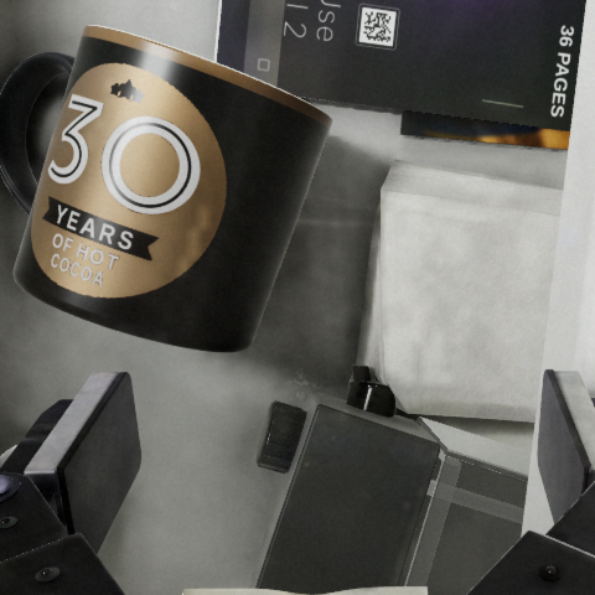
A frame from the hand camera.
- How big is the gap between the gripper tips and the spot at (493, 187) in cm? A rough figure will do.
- 19 cm
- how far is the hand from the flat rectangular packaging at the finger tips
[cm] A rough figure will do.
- 21 cm
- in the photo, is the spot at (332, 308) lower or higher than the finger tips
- Higher
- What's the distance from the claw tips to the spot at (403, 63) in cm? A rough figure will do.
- 21 cm
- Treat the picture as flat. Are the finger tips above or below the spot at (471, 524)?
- Above
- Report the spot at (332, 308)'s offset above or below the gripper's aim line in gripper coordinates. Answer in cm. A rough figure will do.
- Down by 6 cm
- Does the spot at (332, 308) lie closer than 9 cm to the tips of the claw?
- No
